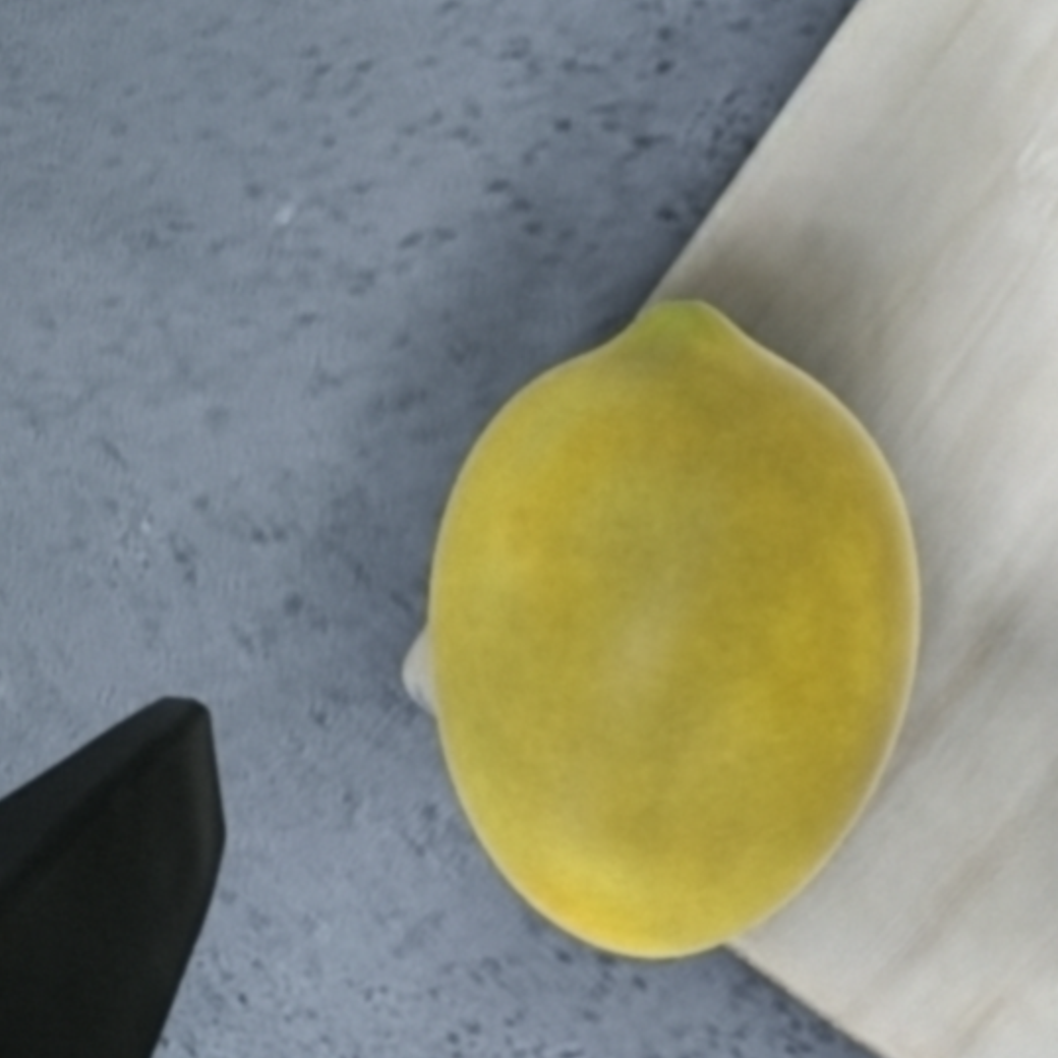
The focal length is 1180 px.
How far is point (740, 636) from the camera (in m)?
0.12
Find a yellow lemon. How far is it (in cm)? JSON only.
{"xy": [758, 596], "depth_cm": 12.5}
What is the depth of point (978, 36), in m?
0.18
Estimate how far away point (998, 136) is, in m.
0.18
